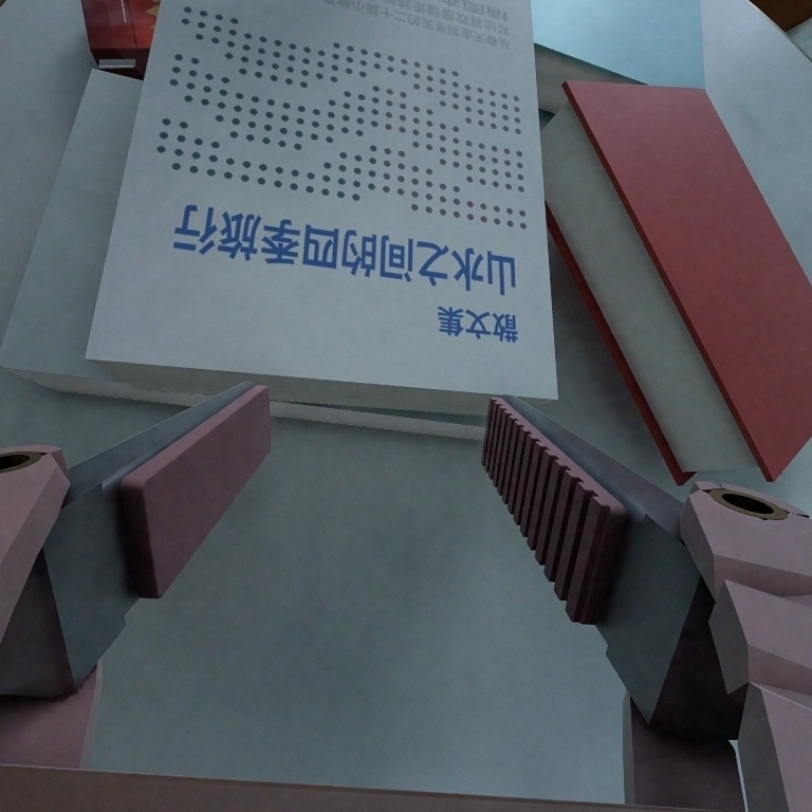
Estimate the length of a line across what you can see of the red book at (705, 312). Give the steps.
True span ≈ 21.4 cm
Opposite edges: (582, 81), (787, 465)
Span in the image = √((787 − 582)² + (465 − 81)²) = 435 px
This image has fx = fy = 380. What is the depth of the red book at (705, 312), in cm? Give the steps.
Depth = focal length × true span ÷ span in the image = 380 × 21.4 ÷ 435 = 18.7 cm
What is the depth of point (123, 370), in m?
0.132
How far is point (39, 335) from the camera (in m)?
0.157
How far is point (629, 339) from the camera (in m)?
0.208
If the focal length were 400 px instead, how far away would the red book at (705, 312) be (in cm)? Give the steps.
Depth = focal length × true span ÷ span in the image = 400 × 21.4 ÷ 435 = 19.7 cm
